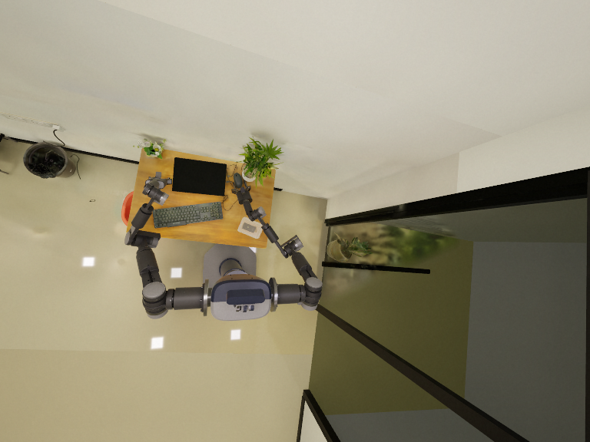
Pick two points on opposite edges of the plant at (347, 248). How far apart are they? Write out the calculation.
True size ≈ 46.0 cm
Edge pixels: (327, 245), (370, 253)
Apparent size = sqrt((370 - 327)^2 + (253 - 245)^2) = 44 px
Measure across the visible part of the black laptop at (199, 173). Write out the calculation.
True size ≈ 22.4 cm
Edge pixels: (197, 193), (201, 160)
Apparent size = sqrt((201 - 197)^2 + (193 - 160)^2) = 33 px
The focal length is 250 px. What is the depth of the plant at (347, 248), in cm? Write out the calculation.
Depth = focal length * true size / apparent size = 250 * 46.0 / 44 = 261.4 cm
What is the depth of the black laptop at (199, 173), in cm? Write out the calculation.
Depth = focal length * true size / apparent size = 250 * 22.4 / 33 = 169.7 cm
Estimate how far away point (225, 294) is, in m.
1.158
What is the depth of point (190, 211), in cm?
170.0
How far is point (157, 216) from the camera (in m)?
1.634
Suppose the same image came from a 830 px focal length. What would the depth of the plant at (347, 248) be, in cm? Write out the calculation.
Depth = focal length * true size / apparent size = 830 * 46.0 / 44 = 867.7 cm
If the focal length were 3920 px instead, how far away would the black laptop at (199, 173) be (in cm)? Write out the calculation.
Depth = focal length * true size / apparent size = 3920 * 22.4 / 33 = 2660.8 cm
